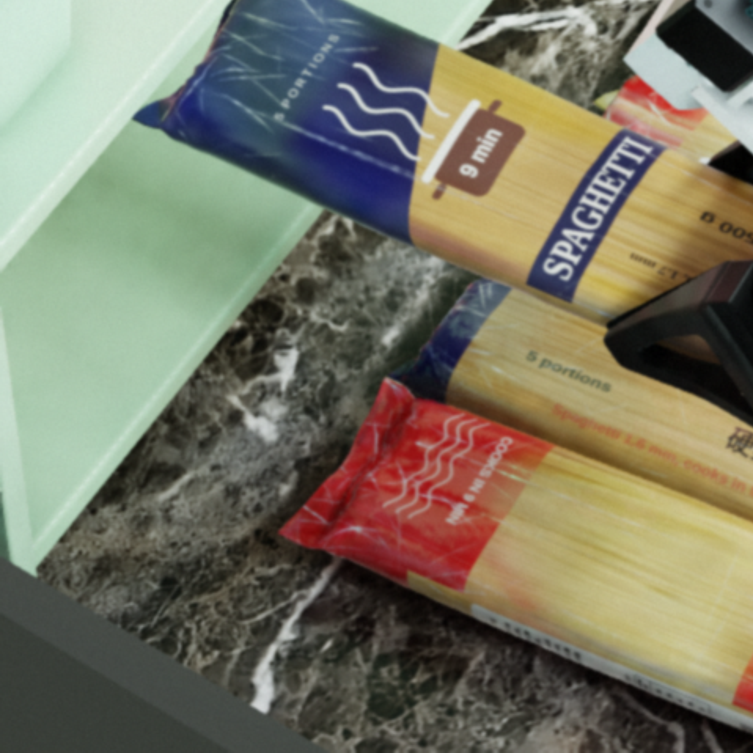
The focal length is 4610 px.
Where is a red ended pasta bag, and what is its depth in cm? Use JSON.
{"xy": [742, 640], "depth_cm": 159.4}
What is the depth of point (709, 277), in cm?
142.0
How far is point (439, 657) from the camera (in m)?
1.633
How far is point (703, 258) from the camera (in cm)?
148.2
